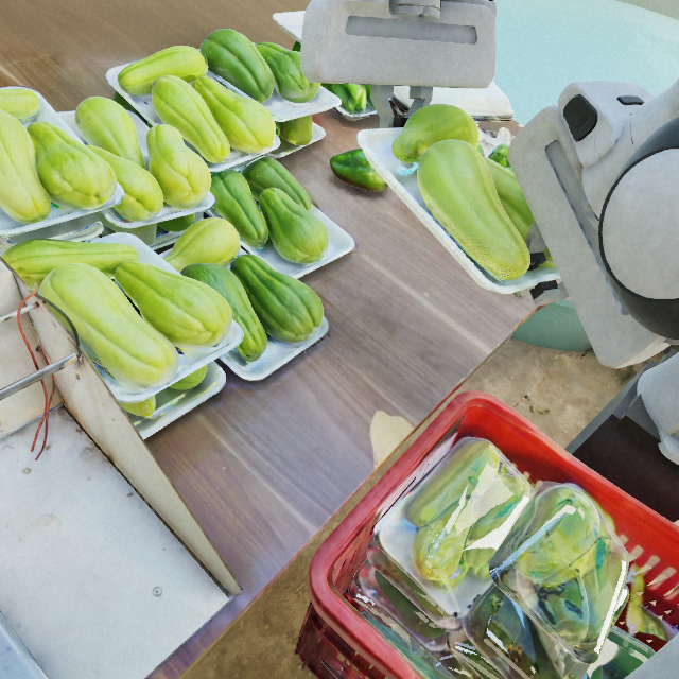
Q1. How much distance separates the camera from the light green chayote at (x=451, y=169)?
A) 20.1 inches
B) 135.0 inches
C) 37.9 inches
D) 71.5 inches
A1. A) 20.1 inches

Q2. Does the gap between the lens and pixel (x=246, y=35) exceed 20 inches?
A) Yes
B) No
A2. A) Yes

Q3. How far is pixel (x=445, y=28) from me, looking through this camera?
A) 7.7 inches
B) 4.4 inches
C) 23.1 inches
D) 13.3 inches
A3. C) 23.1 inches

